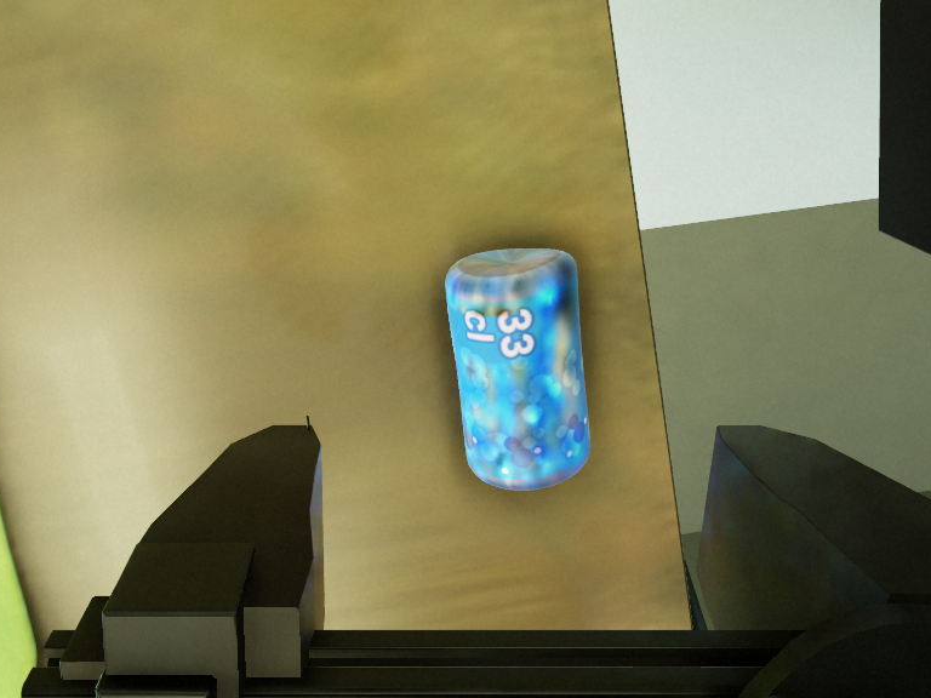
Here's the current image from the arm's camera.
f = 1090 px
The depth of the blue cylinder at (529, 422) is 17.6 cm.
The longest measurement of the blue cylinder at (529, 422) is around 4.0 cm.
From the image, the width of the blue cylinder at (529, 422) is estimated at 2.1 cm.
